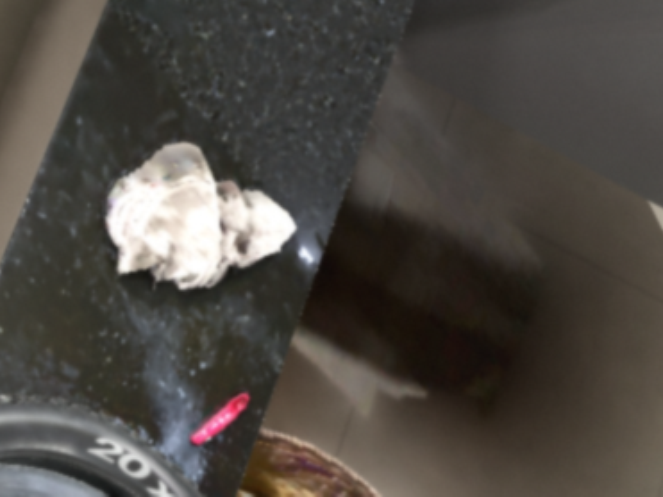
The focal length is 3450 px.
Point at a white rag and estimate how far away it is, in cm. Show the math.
Position in the image: (190, 222)
Edge pixels: (116, 181), (239, 267)
Size in pixels = sqrt((239 - 116)**2 + (267 - 181)**2) = 150 px
Real size ~ 19.6 cm
Depth = focal length * real size / size in pixels = 3450 * 19.6 / 150 = 450.8 cm
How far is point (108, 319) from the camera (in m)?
4.455
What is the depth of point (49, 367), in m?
4.395
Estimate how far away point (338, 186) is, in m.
4.673
